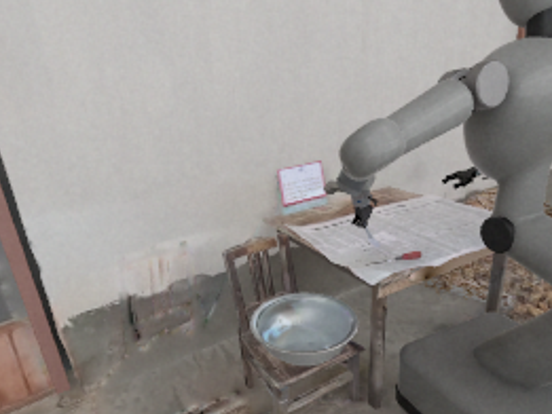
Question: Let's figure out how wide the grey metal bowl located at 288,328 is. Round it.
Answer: roughly 35 cm

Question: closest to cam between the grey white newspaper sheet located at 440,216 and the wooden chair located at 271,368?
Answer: the wooden chair

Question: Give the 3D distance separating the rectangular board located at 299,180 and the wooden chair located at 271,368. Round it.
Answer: roughly 88 cm

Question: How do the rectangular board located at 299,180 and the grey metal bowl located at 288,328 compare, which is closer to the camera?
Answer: the grey metal bowl

